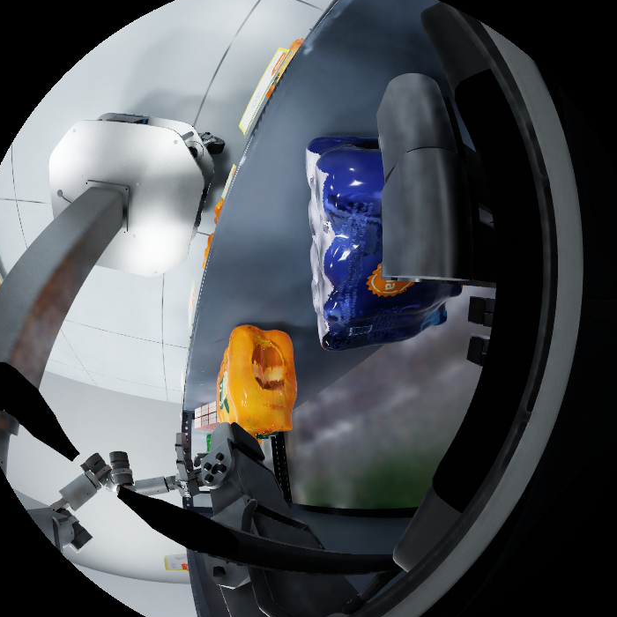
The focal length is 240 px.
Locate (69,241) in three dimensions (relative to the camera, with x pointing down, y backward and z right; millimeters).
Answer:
(-156, -312, -528)

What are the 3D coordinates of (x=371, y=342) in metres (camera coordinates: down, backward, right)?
(0.037, -0.251, 0.069)

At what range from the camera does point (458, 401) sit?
326 millimetres

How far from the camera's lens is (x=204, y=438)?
1.076 meters

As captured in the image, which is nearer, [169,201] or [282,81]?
[282,81]

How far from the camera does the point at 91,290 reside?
3.903 ft

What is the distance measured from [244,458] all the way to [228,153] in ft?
3.564

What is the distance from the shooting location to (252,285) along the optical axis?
0.307 m

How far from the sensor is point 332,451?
1.911 ft

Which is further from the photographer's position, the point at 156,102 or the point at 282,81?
the point at 156,102

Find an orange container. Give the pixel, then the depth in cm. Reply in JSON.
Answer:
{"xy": [268, 406], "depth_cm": 30.6}

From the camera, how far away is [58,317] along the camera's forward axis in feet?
0.992

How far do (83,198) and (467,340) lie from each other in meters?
0.979

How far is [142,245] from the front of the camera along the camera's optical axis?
2.163 ft

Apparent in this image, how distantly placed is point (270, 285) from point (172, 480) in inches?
23.37

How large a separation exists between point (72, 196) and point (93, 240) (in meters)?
0.301

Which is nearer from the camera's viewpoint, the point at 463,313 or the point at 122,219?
the point at 463,313

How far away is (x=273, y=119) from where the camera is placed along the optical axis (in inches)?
6.14
